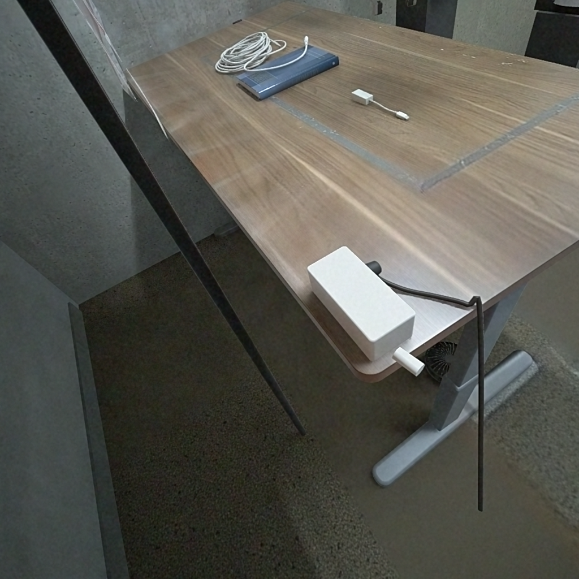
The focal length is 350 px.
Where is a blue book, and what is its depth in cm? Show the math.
Position in the image: (265, 84)
Edges: (245, 89), (329, 52)
Size in the image = sqrt((329 - 245)**2 + (89 - 52)**2) = 92 px
Physical size ~ 24.6 cm
Distance = focal length * physical size / size in the image = 350 * 24.6 / 92 = 93.6 cm
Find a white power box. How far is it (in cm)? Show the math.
Position in the image: (332, 276)
Edges: (329, 254), (396, 346)
Size in the image = sqrt((396 - 329)**2 + (346 - 254)**2) = 114 px
Physical size ~ 14.1 cm
Distance = focal length * physical size / size in the image = 350 * 14.1 / 114 = 43.3 cm
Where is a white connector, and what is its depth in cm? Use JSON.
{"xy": [362, 98], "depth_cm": 76.0}
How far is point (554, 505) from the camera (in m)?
0.949
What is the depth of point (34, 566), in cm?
80.2
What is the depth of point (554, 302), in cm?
129.9
